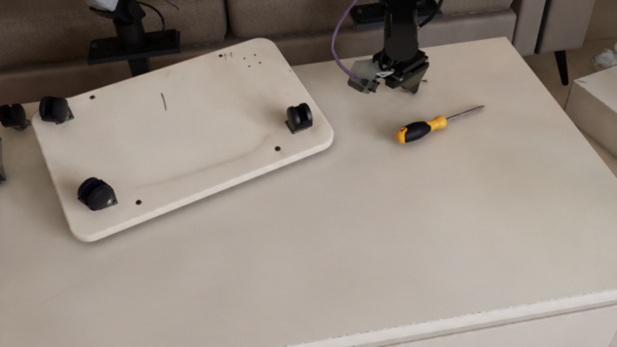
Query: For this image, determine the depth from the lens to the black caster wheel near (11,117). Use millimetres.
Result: Around 1190 mm.
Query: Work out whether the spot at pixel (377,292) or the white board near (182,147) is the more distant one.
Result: The white board near (182,147).
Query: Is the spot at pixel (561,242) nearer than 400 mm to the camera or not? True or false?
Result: False.
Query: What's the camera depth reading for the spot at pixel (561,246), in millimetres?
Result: Around 941 mm.
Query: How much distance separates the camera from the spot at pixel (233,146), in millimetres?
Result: Around 1093 mm.
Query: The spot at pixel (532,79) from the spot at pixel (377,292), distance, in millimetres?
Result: Around 629 mm.
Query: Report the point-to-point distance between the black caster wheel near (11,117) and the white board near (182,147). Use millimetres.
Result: Around 376 mm.
